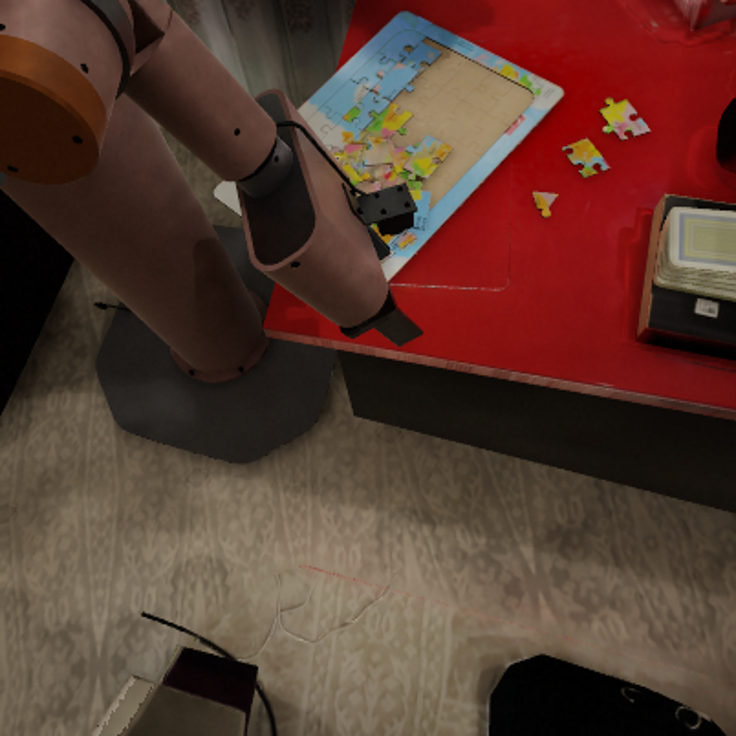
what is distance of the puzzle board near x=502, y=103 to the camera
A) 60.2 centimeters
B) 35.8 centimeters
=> A) 60.2 centimeters
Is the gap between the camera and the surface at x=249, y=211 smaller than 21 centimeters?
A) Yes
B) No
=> B) No
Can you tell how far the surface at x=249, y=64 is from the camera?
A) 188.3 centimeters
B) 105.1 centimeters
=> B) 105.1 centimeters
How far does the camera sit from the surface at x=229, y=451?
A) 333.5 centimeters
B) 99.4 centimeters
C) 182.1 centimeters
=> B) 99.4 centimeters
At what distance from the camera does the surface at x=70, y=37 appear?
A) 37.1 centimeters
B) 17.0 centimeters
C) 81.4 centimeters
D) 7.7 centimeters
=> B) 17.0 centimeters
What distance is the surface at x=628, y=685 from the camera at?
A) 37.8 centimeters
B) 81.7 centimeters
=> B) 81.7 centimeters
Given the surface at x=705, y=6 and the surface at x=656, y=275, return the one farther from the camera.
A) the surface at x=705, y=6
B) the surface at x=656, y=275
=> A) the surface at x=705, y=6
